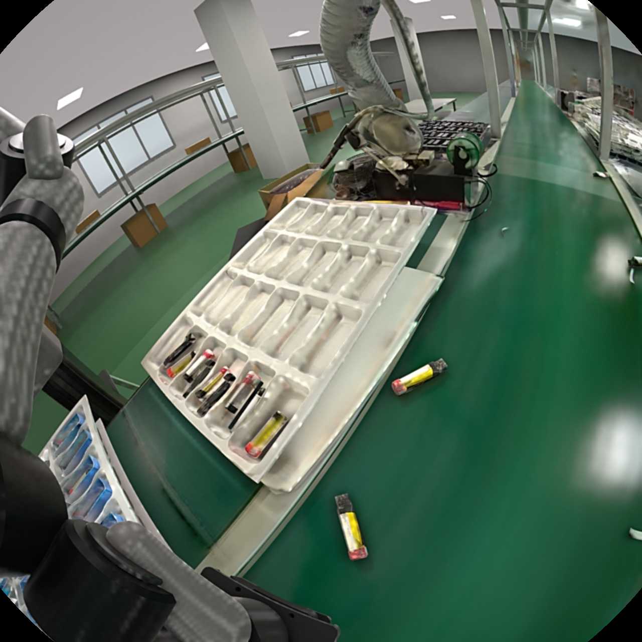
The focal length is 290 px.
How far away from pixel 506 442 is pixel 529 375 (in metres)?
0.088

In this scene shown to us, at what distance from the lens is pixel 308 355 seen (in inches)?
13.48

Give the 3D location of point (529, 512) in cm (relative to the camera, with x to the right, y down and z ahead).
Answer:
(19.6, 18.0, 17.7)

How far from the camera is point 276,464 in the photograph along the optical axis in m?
0.276

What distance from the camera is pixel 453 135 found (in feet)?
2.508

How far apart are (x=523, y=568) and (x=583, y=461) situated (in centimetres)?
12.4

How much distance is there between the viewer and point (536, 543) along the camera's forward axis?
0.153m

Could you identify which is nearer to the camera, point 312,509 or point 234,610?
point 234,610

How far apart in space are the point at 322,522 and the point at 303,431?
0.102 m

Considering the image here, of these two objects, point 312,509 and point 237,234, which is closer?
point 312,509

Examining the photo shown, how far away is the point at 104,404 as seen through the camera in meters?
0.534

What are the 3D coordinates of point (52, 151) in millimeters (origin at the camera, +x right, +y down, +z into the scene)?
(-198, -125, 119)

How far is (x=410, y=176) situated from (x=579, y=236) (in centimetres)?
37.6

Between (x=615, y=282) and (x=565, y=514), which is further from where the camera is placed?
(x=615, y=282)

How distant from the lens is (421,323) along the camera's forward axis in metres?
0.369

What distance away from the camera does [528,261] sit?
1.258 ft

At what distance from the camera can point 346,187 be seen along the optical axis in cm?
62.0
